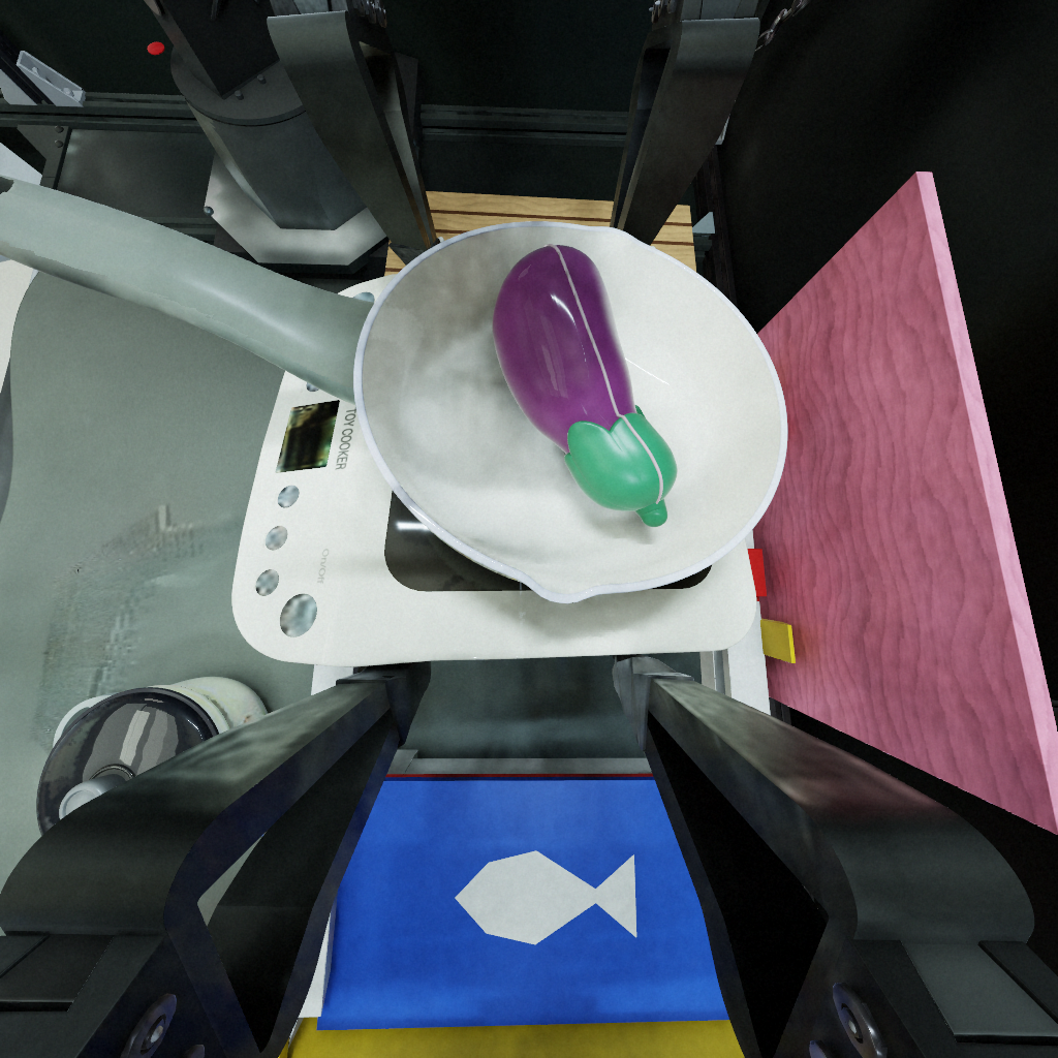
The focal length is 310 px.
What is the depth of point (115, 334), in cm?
32.4
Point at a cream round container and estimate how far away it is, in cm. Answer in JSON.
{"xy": [216, 693], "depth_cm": 24.3}
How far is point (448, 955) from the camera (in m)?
0.150
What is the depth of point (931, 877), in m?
0.036
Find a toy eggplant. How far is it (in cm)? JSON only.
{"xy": [565, 394], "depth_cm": 8.4}
